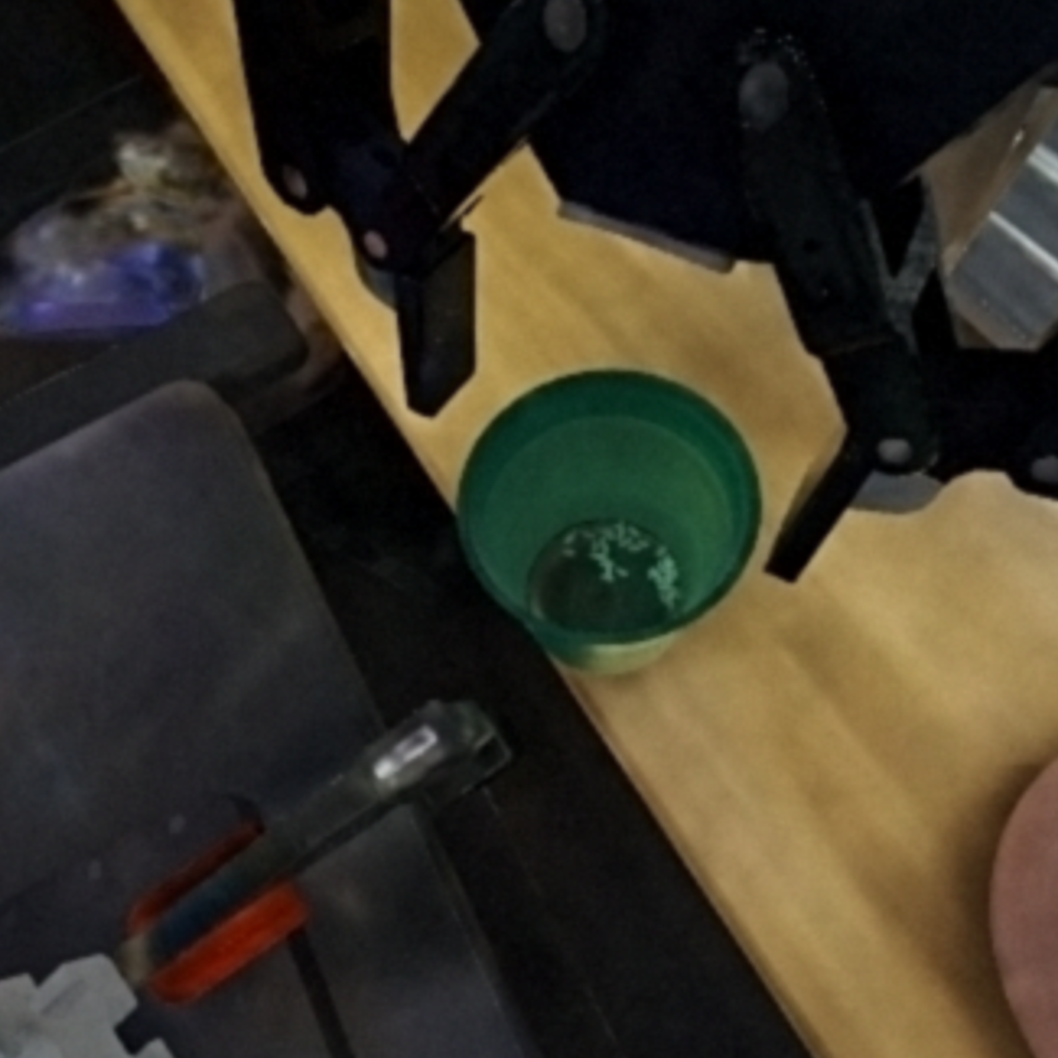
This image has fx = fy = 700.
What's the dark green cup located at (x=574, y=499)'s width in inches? approx. 2.9 inches
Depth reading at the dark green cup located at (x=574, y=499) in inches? approx. 9.5 inches
